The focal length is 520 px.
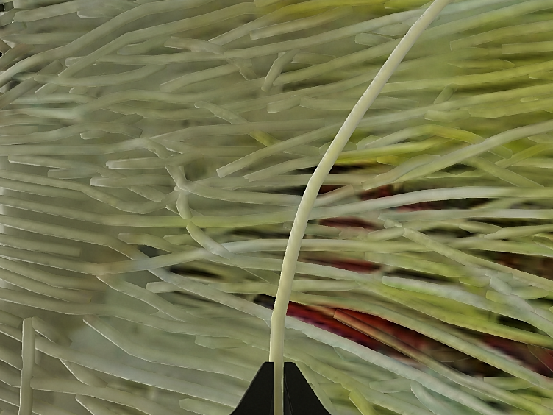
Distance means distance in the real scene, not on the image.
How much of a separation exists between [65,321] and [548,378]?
0.181 m

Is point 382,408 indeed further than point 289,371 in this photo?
Yes

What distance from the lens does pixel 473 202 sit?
0.675 ft

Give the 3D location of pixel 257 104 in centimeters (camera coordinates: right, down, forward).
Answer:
(-0.8, -4.3, 21.6)

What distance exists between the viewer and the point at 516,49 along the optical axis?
0.197 metres

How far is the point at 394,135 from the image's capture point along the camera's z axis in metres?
0.197

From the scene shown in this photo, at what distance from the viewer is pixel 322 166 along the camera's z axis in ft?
0.521

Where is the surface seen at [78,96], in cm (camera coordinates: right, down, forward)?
(-8.6, -4.8, 22.3)

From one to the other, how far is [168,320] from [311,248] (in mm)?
62

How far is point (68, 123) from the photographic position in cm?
22.9

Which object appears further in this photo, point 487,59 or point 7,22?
point 7,22

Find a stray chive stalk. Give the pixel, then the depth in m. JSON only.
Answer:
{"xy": [401, 51], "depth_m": 0.164}

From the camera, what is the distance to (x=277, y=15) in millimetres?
208

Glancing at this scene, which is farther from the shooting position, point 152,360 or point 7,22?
point 7,22

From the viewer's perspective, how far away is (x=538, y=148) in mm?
195

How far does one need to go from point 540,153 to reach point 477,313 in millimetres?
66

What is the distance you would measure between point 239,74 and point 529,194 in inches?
4.91

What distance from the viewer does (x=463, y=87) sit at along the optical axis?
0.200 m
